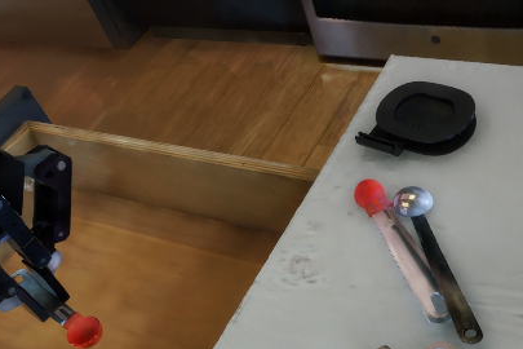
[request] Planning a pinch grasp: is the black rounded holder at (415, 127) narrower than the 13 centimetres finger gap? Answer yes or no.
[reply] Yes.
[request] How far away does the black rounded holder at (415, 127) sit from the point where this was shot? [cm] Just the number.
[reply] 42.4
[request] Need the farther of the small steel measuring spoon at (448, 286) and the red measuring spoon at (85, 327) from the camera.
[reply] red measuring spoon
